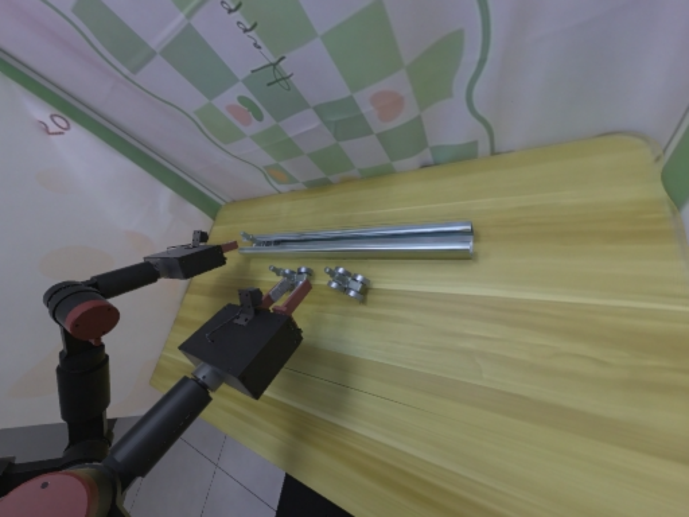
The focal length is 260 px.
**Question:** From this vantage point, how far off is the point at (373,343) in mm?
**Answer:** 449

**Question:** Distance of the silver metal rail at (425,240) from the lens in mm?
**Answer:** 470

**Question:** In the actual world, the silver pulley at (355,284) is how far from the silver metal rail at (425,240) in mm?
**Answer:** 151

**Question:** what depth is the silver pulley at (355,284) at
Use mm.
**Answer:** 480

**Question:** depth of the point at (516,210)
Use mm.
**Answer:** 415

